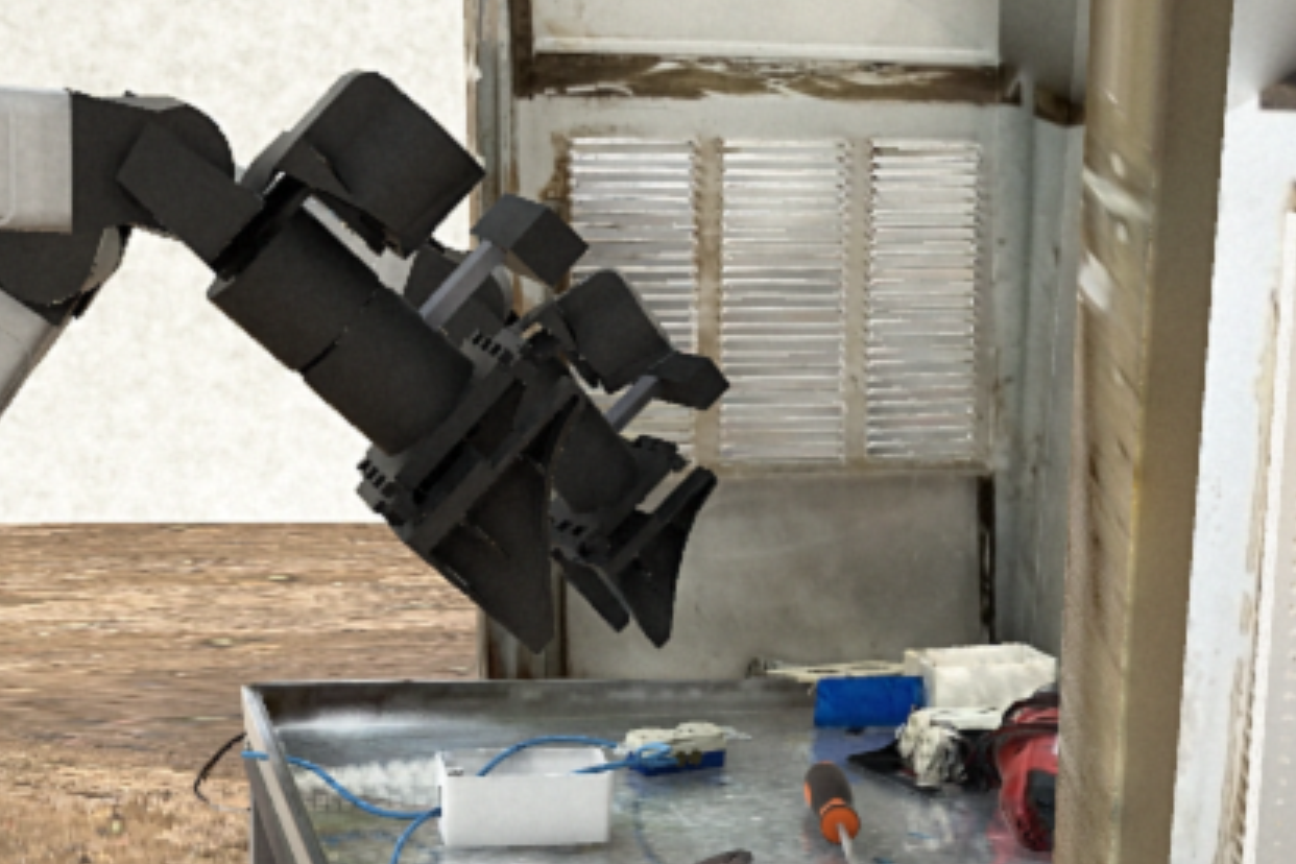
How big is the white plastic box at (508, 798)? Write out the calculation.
True size ≈ 10.6 cm
Opposite edges: (439, 798), (613, 798)
Size in pixels = 613 - 439 = 174 px
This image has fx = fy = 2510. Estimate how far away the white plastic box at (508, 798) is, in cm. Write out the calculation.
Depth = focal length × true size / size in pixels = 2510 × 10.6 / 174 = 152.9 cm
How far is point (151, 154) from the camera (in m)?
1.016
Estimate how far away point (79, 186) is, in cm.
101.3
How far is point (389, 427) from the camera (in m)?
1.091
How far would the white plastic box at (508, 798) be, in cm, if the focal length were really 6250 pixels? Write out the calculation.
Depth = focal length × true size / size in pixels = 6250 × 10.6 / 174 = 380.7 cm
